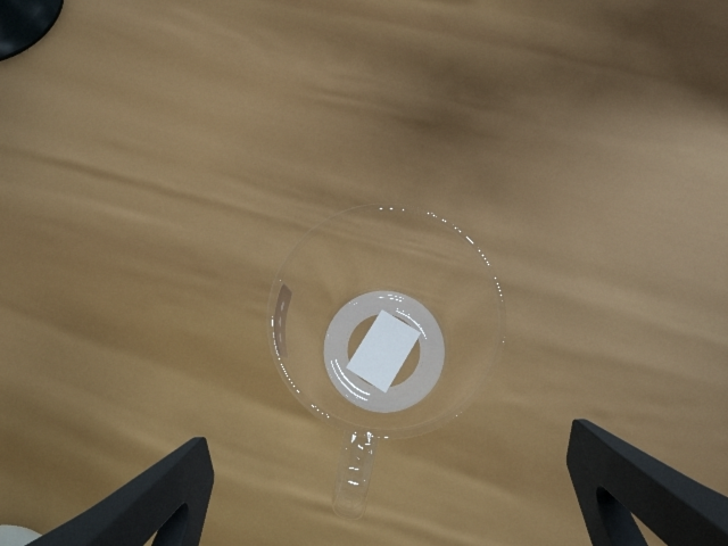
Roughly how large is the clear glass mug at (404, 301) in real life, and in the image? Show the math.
True span ≈ 7.5 cm
Edges: (302, 405), (469, 237)
Span in pixels = √((469 - 302)² + (405 - 237)²) = 237 px
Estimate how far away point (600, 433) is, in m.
0.095
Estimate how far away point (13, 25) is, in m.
0.291
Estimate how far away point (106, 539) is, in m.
0.072
